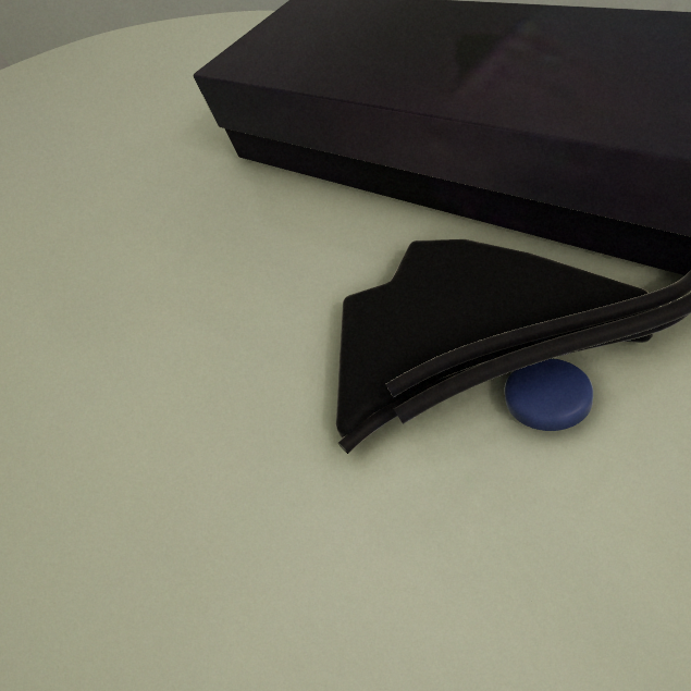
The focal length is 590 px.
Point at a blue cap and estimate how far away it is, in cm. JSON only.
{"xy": [559, 406], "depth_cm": 21.4}
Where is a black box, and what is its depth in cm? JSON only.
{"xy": [490, 78], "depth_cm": 26.9}
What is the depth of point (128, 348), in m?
0.300
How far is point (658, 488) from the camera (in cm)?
19.7
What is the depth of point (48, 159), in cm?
45.6
